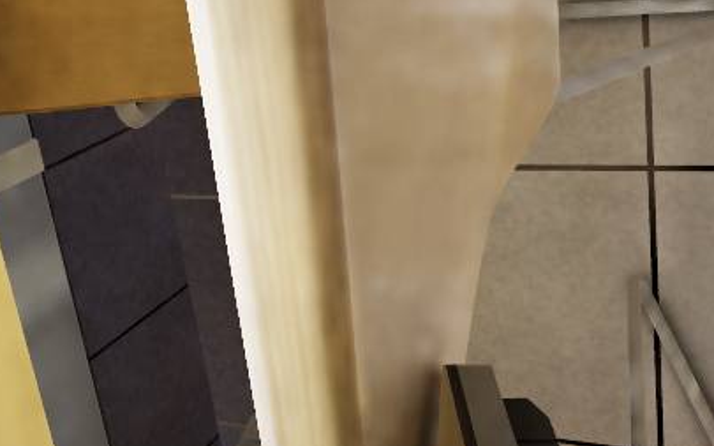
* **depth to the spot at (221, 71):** 7 centimetres.
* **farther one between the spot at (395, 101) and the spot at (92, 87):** The spot at (92, 87).
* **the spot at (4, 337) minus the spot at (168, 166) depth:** -78 centimetres.
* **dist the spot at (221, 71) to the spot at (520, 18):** 27 centimetres.
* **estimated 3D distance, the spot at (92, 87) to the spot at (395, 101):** 50 centimetres.
